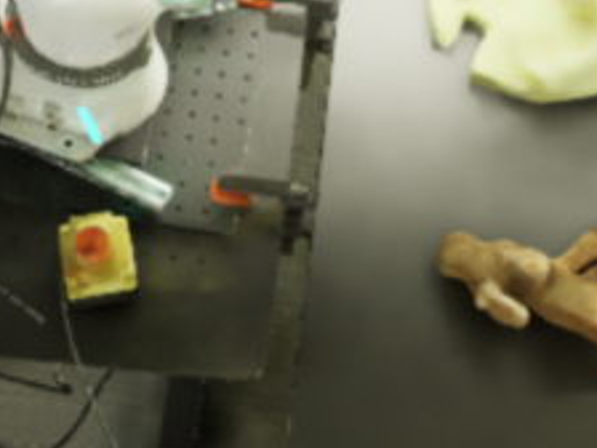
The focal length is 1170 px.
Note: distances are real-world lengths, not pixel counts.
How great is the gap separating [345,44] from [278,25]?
9.8 cm

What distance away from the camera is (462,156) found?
129.6 centimetres

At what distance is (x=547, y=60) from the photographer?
4.273ft

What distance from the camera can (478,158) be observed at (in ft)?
4.254

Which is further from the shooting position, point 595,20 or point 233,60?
point 595,20

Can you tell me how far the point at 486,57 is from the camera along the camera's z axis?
1.306m

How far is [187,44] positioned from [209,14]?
0.039 metres

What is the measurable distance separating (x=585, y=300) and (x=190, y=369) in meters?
0.399

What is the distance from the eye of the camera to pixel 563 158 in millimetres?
1304

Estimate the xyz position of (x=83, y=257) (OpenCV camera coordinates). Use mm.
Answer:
(-195, 30, 1074)

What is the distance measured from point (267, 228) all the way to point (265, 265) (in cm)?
3.9

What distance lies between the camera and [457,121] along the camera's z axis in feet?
4.289

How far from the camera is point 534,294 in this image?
1197 millimetres

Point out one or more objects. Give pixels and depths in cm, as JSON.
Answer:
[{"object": "emergency stop switch", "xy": [94, 278], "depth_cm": 109.5}]

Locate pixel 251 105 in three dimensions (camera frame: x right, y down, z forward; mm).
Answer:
(-48, -124, 1222)

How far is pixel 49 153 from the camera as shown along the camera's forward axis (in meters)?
1.164
